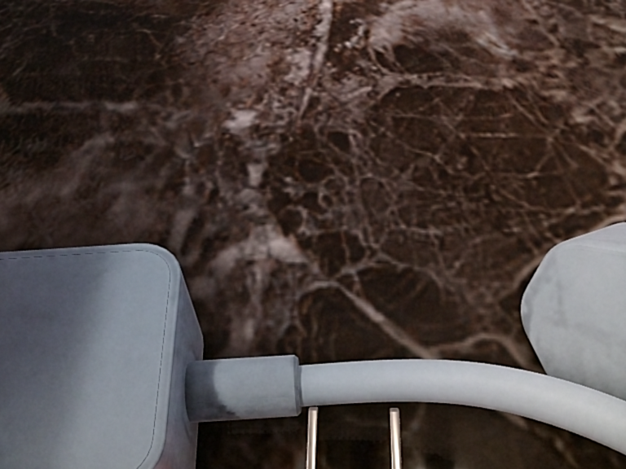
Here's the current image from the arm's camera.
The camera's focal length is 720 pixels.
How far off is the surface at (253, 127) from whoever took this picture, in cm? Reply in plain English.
The estimated depth of the surface at (253, 127) from the camera is 18.2 centimetres.
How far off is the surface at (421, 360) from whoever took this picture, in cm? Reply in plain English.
The estimated depth of the surface at (421, 360) from the camera is 11.5 centimetres.
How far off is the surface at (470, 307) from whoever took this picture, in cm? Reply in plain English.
The estimated depth of the surface at (470, 307) from the camera is 14.5 centimetres.
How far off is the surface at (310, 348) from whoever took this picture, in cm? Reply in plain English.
The estimated depth of the surface at (310, 348) from the camera is 14.1 centimetres.
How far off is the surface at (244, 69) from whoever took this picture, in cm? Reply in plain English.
The estimated depth of the surface at (244, 69) from the camera is 19.8 centimetres.
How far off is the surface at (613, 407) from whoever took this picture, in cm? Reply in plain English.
The estimated depth of the surface at (613, 407) from the camera is 9.8 centimetres.
